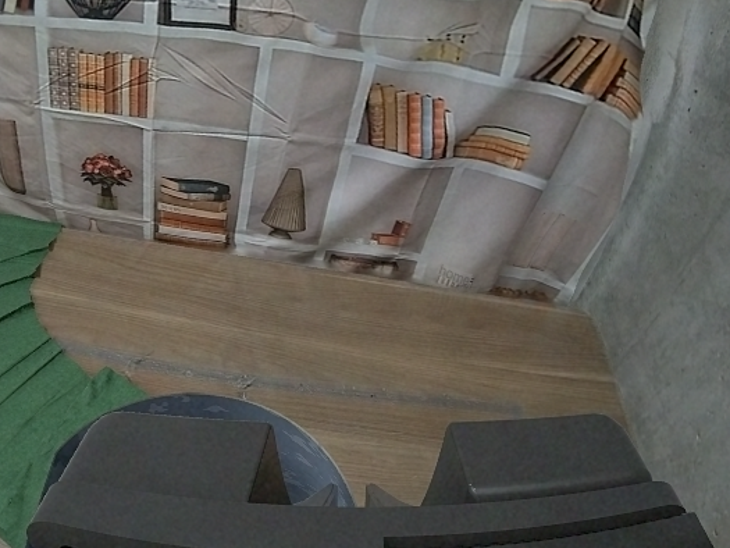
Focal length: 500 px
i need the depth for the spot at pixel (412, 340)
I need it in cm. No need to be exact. 81 cm
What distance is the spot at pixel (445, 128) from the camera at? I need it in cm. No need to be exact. 74 cm
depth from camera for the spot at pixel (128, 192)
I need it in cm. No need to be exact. 80 cm
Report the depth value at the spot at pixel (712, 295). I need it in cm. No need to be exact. 62 cm
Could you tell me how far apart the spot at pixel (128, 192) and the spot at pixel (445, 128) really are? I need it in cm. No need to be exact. 55 cm
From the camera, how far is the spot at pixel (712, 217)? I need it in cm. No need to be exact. 64 cm
